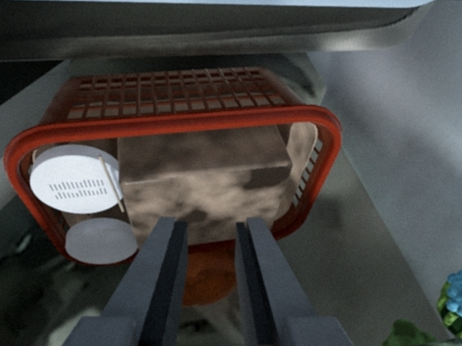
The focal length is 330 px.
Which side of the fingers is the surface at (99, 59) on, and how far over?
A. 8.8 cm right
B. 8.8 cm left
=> B. 8.8 cm left
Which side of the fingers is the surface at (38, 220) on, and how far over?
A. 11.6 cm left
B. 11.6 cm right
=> A. 11.6 cm left
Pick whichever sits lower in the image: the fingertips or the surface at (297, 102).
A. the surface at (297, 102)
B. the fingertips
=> B. the fingertips
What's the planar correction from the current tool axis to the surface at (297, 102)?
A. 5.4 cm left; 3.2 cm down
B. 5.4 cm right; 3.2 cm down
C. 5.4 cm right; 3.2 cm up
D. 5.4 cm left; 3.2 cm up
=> C. 5.4 cm right; 3.2 cm up
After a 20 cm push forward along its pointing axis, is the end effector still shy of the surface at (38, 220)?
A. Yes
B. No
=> B. No
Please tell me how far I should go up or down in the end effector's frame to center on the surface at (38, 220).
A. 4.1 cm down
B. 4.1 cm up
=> A. 4.1 cm down
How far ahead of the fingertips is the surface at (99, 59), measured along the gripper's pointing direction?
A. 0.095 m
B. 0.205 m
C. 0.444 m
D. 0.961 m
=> B. 0.205 m
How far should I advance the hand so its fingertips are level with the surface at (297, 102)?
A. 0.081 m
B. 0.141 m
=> B. 0.141 m
